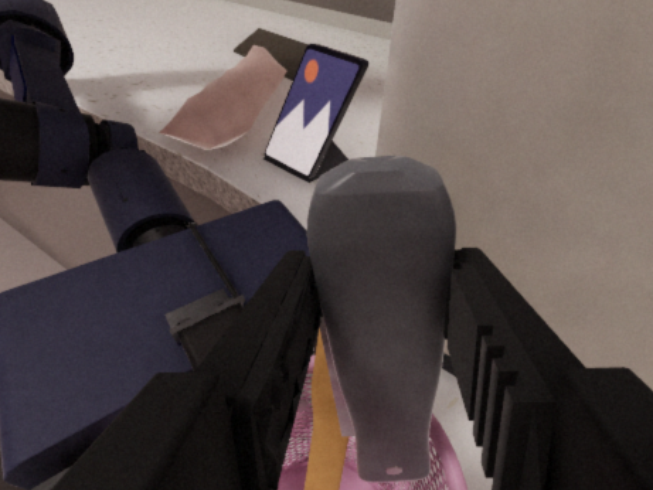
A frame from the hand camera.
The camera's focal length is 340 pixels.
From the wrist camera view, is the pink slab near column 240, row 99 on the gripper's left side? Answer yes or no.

Yes

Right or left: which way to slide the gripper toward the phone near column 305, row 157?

Left

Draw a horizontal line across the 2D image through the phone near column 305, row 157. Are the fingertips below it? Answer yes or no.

Yes

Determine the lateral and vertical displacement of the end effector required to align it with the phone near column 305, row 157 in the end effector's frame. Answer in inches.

Left: 3.0 inches; down: 0.7 inches

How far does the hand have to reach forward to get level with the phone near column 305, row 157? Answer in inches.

12.0 inches

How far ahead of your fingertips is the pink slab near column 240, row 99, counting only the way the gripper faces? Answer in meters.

0.387 meters

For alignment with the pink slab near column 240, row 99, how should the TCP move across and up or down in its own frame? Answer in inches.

Left: 6.6 inches; up: 1.6 inches

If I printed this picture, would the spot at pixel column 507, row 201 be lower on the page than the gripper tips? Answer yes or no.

No

